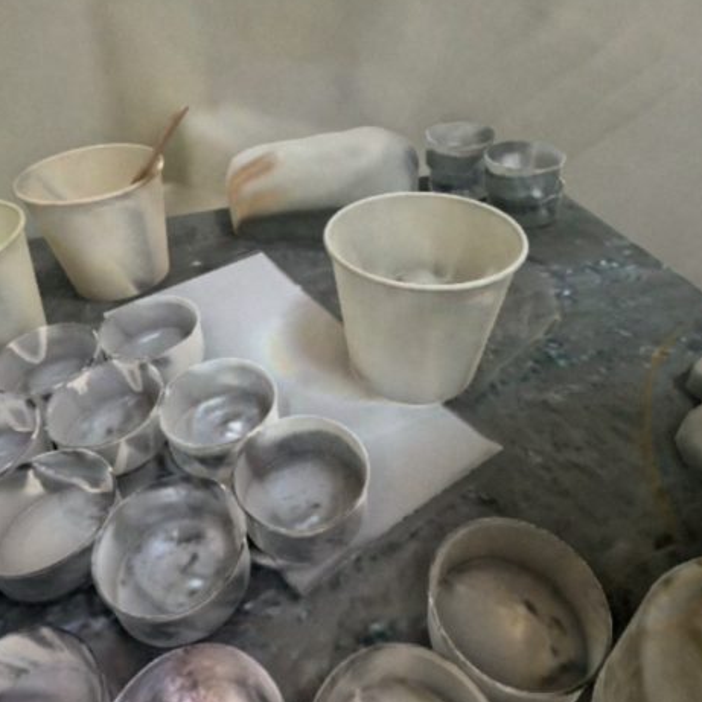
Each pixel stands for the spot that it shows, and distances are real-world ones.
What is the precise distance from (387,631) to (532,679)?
0.036 m

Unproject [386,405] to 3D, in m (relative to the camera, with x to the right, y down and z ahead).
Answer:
(0.013, 0.020, 0.213)

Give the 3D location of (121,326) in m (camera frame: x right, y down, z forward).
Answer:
(-0.101, -0.011, 0.235)

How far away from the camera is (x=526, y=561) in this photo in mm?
166

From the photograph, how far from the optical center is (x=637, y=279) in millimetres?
274

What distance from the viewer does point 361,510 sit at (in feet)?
0.554

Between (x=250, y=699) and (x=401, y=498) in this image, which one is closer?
(x=250, y=699)

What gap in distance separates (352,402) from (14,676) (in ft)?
0.422

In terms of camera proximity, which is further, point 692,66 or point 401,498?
point 692,66

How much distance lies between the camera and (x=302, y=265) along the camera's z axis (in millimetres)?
291

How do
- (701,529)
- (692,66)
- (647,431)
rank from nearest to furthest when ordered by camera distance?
(701,529) < (647,431) < (692,66)

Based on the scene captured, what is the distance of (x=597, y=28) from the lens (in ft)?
1.167

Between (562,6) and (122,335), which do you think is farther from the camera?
(562,6)

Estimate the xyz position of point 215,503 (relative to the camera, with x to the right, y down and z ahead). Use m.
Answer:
(-0.043, 0.047, 0.174)

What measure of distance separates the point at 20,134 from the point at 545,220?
307 mm

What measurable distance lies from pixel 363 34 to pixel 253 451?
26.4 cm

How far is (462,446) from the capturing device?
0.651 feet

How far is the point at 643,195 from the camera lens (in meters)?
0.459

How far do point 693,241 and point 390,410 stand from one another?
434 mm

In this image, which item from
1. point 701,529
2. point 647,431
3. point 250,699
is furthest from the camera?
point 647,431

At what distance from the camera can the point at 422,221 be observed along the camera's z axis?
0.224 m

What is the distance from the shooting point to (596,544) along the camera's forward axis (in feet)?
0.570

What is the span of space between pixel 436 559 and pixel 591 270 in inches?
7.39
